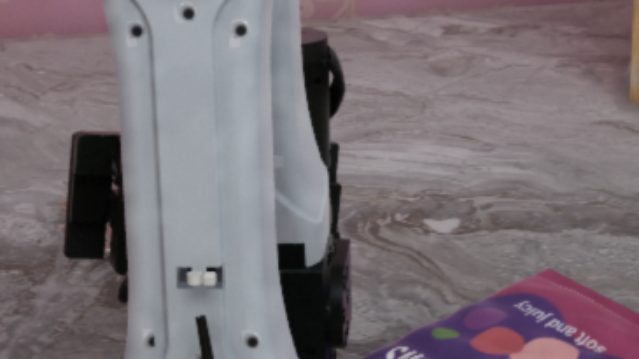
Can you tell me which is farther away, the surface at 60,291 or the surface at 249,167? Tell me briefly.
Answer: The surface at 60,291, by depth.
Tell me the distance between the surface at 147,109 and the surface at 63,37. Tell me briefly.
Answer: Straight line: 0.778 m.
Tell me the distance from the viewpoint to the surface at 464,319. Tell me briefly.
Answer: 0.989 m from the camera.
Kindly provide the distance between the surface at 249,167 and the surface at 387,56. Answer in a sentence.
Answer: The distance is about 0.714 m.
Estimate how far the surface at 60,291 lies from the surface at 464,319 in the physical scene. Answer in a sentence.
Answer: My estimate is 0.231 m.
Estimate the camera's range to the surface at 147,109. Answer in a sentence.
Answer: That's 0.618 m.
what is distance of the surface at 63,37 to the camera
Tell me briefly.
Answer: Around 1.381 m.
